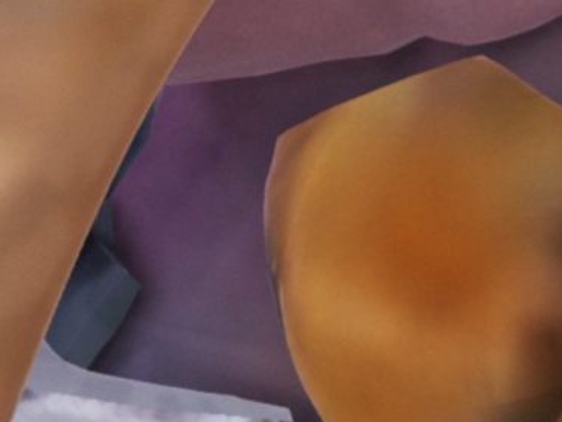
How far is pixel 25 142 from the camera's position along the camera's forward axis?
0.561ft

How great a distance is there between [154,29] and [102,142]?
0.105ft

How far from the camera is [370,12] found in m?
0.30

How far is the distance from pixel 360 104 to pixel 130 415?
0.414ft

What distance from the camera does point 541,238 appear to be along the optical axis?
149 millimetres

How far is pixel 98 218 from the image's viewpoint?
351 mm

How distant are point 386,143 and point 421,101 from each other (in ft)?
0.05

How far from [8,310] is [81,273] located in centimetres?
14.1

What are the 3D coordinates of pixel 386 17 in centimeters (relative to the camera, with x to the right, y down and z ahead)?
(4.7, -8.5, 29.4)

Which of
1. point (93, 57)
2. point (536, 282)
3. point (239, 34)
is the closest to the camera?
point (536, 282)

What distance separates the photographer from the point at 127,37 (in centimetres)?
17.8

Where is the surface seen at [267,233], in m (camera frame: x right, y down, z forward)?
(-0.004, 0.008, 0.233)

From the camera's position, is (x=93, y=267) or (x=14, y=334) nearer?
(x=14, y=334)

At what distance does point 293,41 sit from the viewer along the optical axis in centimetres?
29.5

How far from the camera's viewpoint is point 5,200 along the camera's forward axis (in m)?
0.17

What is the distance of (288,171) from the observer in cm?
22.0

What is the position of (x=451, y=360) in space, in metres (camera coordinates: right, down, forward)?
(0.041, 0.036, 0.156)

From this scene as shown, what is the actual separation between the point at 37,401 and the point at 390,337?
0.433 feet

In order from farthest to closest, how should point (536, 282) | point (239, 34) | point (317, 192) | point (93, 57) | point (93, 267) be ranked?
point (93, 267)
point (239, 34)
point (317, 192)
point (93, 57)
point (536, 282)

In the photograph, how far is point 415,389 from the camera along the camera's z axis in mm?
162

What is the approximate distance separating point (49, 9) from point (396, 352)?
0.12 meters

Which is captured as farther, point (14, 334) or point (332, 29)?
point (332, 29)
